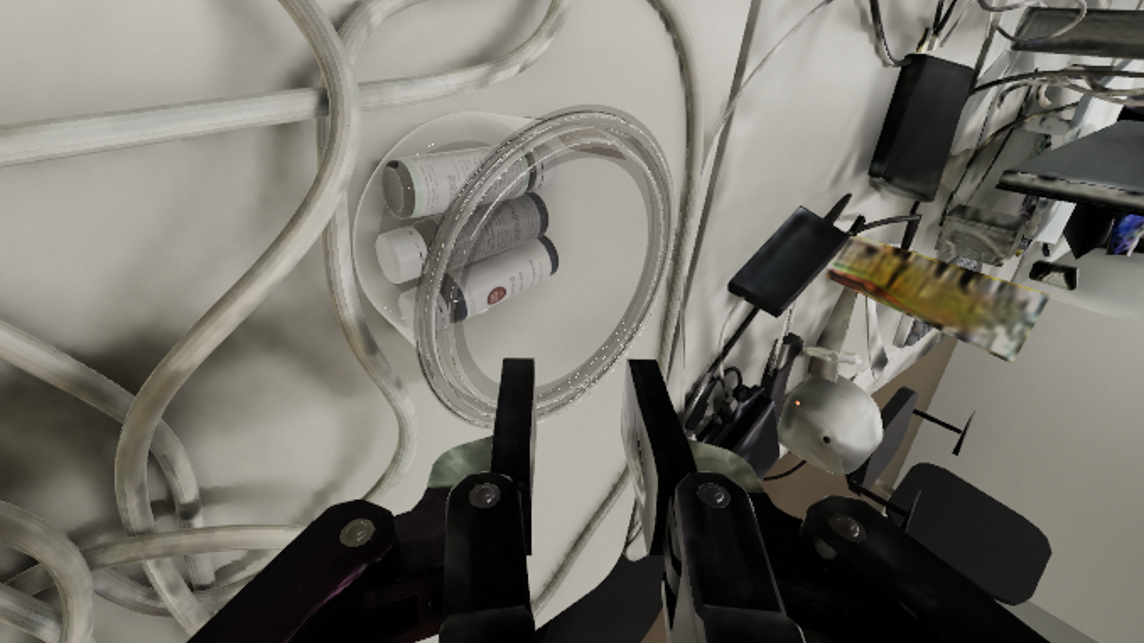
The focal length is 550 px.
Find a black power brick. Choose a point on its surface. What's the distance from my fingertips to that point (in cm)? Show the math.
Where the fingertips would meet: at (578, 394), depth ≈ 13.4 cm
Black power brick: at (937, 108), depth ≈ 54.5 cm
Ahead = object depth - fingertip depth = 54.5 - 13.4 = 41.1 cm
Right of the fingertips ≈ 38.6 cm
Down from the fingertips ≈ -19.7 cm
Straight-line distance = √(ahead² + right² + down²) = √(41.1² + 38.6² + (-19.7)²) = 59.7 cm
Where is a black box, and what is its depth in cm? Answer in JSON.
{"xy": [775, 269], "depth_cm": 45.3}
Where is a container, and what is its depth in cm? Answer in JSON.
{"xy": [383, 269], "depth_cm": 20.3}
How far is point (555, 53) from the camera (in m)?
0.263
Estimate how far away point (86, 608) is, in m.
0.180
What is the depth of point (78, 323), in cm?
17.9
